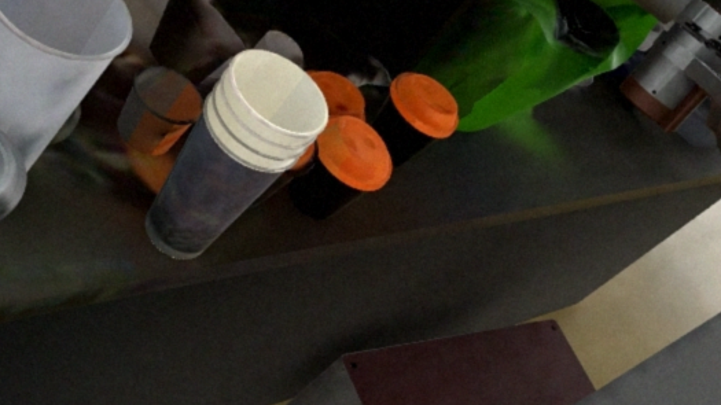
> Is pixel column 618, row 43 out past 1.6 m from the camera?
no
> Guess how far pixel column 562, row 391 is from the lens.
roughly 1.74 m
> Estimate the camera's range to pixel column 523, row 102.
roughly 1.21 m
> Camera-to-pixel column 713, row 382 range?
roughly 1.26 m
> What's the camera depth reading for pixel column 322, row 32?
roughly 1.11 m
